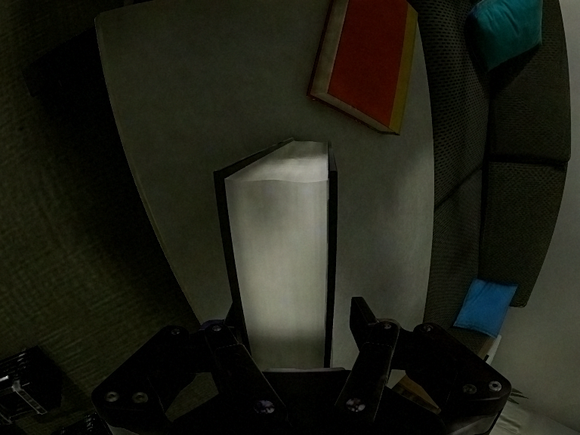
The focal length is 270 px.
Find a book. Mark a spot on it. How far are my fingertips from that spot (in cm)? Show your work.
Where the fingertips would meet: at (299, 307), depth ≈ 16.5 cm
Book: at (292, 220), depth ≈ 11.0 cm
Forward = object depth - fingertip depth = 11.0 - 16.5 = -5.5 cm
Right of the fingertips ≈ -0.5 cm
Down from the fingertips ≈ -5.5 cm
Total distance = √(forward² + right² + down²) = √((-5.5)² + (-0.5)² + (-5.5)²) = 7.8 cm
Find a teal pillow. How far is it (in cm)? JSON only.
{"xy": [491, 37], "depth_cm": 49.7}
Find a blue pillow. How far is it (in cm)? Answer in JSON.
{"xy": [495, 301], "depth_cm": 99.9}
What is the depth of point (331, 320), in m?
0.12
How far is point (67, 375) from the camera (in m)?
0.57
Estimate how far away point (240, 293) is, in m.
0.12
